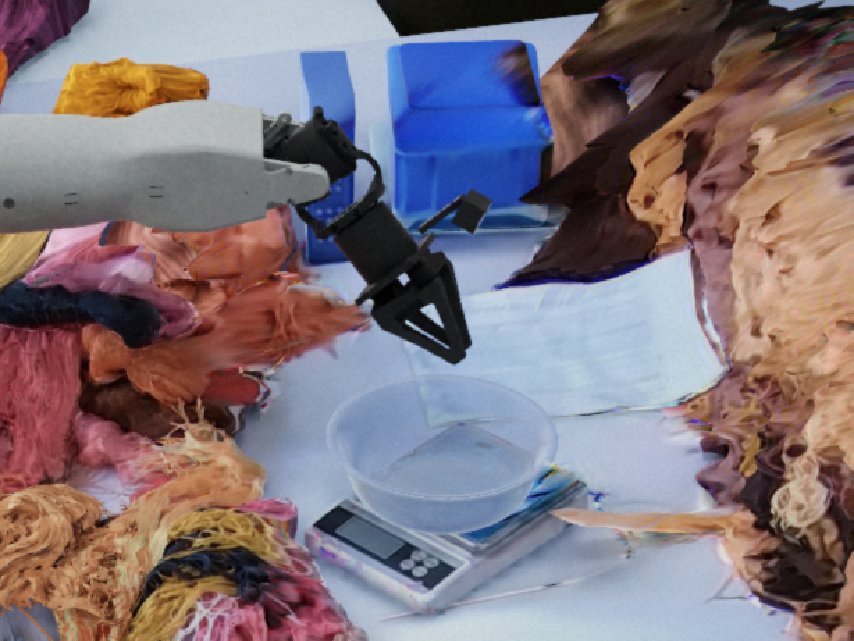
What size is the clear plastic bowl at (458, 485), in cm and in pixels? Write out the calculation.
True size ≈ 19.5 cm
Opposite edges: (331, 453), (556, 453)
Size in the image = 556 − 331 = 225 px
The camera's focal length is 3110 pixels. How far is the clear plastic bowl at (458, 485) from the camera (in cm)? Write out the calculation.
Distance from the camera = focal length × true size / size in the image = 3110 × 19.5 / 225 = 269.5 cm
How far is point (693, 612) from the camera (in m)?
2.66
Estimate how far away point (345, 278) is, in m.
3.16
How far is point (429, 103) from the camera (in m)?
3.24
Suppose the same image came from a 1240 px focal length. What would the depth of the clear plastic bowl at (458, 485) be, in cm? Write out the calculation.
Distance from the camera = focal length × true size / size in the image = 1240 × 19.5 / 225 = 107.5 cm
